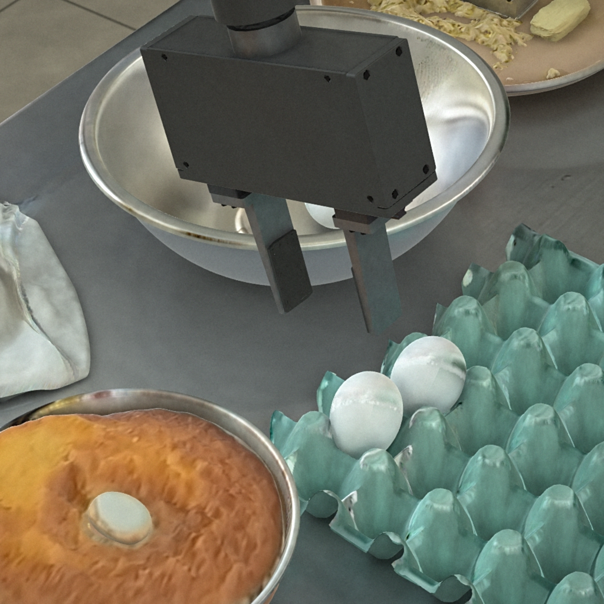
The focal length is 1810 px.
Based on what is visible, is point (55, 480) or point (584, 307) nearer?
point (55, 480)

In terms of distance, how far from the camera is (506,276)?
116.9 cm

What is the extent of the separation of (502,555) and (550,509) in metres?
0.04

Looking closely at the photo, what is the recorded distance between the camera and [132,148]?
1270mm

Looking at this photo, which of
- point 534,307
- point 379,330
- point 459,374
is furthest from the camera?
point 534,307

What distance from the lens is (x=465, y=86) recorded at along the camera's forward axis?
127.1 centimetres

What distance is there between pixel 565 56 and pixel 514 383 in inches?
15.40

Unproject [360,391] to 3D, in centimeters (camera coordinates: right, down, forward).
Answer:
(3.4, 5.3, 105.9)

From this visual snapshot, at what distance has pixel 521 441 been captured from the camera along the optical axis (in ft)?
3.53

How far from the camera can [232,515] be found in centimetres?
96.8

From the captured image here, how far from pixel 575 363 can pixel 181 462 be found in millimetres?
290

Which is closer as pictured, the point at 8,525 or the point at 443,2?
the point at 8,525

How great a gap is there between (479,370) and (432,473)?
0.07m

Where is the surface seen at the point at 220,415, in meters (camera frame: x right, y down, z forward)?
(-0.046, 0.065, 1.032)

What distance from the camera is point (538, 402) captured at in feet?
3.70

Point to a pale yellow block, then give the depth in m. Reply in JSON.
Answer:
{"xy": [561, 17], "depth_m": 1.439}

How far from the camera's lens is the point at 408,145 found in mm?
933

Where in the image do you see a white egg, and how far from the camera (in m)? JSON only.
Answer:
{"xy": [353, 426], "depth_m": 1.059}

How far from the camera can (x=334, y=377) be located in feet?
3.68
